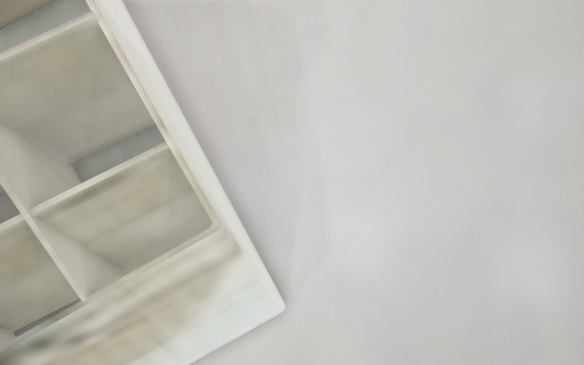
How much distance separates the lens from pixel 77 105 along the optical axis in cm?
25.9

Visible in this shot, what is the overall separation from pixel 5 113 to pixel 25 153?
1.9 centimetres

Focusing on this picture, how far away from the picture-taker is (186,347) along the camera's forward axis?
11.32 inches

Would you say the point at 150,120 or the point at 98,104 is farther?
the point at 150,120

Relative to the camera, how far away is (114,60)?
0.241m

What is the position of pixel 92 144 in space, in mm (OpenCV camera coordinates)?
(-94, -18, 296)

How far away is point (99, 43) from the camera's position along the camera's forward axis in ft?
0.746

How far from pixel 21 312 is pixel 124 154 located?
0.281 feet

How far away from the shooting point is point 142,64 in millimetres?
251

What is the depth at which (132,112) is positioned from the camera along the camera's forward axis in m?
0.285

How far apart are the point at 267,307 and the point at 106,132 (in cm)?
11.1

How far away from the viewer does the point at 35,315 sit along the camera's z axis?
291mm

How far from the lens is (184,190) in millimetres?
260

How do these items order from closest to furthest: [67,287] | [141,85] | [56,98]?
[141,85] < [56,98] < [67,287]

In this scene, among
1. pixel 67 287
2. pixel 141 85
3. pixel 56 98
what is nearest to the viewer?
pixel 141 85

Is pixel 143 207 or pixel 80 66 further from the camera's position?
pixel 143 207

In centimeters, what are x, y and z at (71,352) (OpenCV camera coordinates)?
(-9.1, 7.0, 25.7)

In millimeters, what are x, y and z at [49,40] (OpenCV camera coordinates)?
(-82, -48, 213)

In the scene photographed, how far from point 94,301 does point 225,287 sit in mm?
56

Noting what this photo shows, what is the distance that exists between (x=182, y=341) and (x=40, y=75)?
13.1cm

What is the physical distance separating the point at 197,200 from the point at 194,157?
0.021m

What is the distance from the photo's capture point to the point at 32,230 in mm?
236
